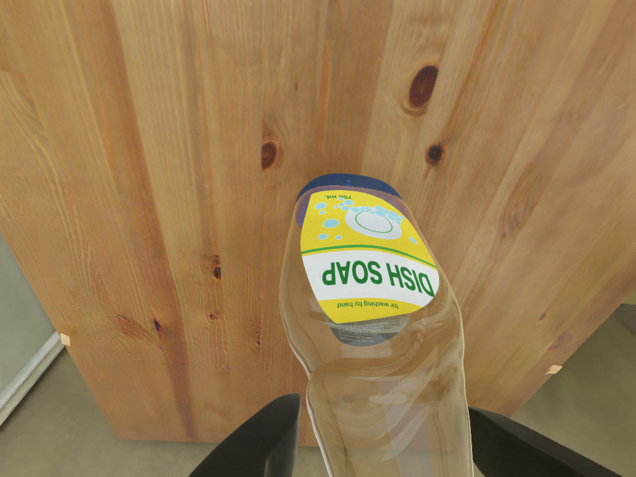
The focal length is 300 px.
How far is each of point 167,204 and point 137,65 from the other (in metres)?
0.12

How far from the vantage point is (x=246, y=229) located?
0.32m

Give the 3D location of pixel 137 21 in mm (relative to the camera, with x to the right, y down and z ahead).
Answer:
(-131, -158, 217)

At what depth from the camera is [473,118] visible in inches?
10.10

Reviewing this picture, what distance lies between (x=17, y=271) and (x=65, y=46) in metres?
0.66

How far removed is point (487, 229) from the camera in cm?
32.0

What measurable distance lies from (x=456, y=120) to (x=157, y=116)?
25.6 centimetres

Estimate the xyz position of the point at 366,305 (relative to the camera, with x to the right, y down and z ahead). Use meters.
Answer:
(0.022, 0.031, 0.137)

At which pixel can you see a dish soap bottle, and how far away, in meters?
[388,362], 0.114 meters

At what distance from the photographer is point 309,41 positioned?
0.736 ft

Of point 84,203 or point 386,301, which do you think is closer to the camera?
point 386,301

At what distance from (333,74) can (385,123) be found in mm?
59

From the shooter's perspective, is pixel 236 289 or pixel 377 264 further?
pixel 236 289

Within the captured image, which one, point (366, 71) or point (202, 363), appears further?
point (202, 363)

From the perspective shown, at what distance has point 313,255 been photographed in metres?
0.17

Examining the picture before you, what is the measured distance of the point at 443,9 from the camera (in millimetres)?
214

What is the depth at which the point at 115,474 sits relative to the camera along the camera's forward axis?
0.59 m

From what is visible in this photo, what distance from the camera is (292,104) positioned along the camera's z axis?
0.25 m
